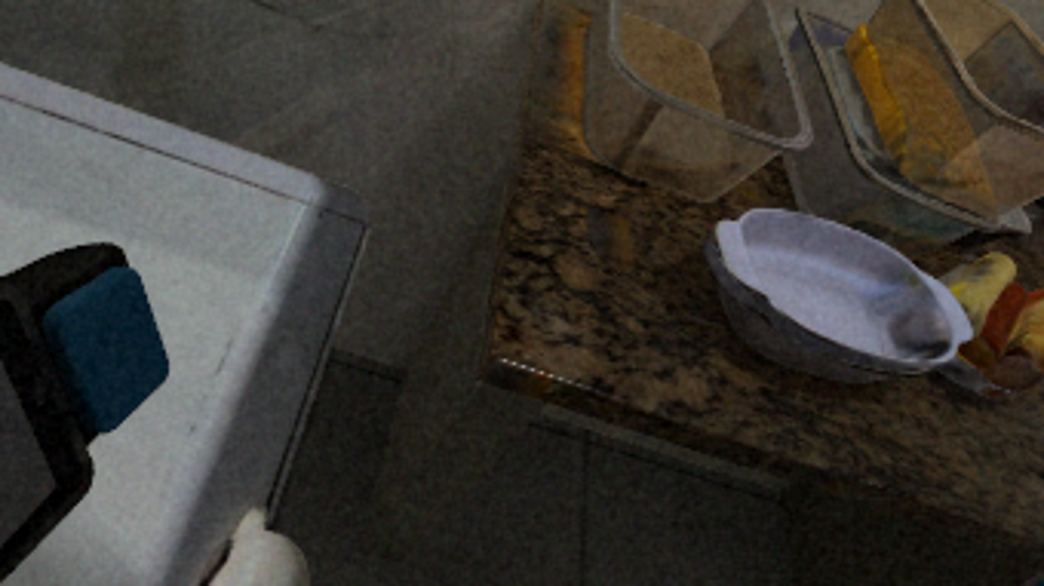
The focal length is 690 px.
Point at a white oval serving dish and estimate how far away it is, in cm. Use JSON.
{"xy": [876, 293], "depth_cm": 62.6}
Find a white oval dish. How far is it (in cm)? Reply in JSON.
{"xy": [787, 345], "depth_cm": 53.2}
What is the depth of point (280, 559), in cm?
34.8
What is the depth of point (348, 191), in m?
0.527
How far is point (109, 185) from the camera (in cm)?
45.9
